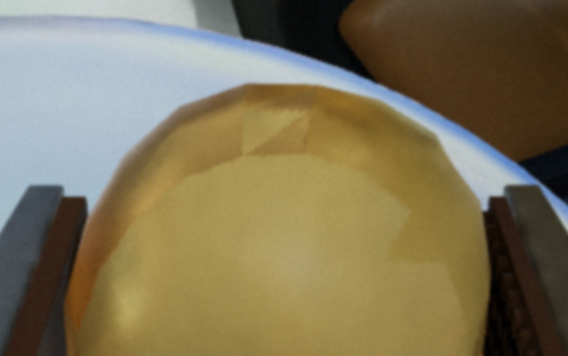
The estimated depth of the point at <159, 251> from the camera is 132 millimeters.
The point at <393, 77> lies at roughly 322 millimeters from the camera.
The point at <202, 167> sits 134 millimeters from the camera.
